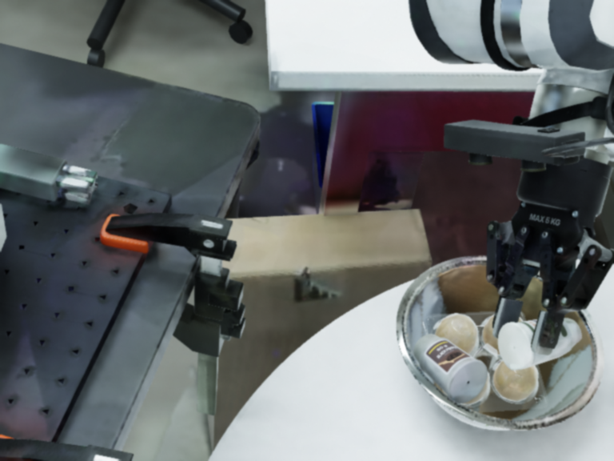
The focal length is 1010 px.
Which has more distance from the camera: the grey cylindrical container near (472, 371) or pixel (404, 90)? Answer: pixel (404, 90)
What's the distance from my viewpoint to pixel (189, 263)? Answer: 79.9cm
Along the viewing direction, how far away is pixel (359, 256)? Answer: 146.7cm
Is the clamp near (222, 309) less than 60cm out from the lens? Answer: no
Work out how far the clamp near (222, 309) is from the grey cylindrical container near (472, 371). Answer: 24.1cm
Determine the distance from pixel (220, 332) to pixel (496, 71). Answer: 64.7cm
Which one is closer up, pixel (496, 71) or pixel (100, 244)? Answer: pixel (100, 244)
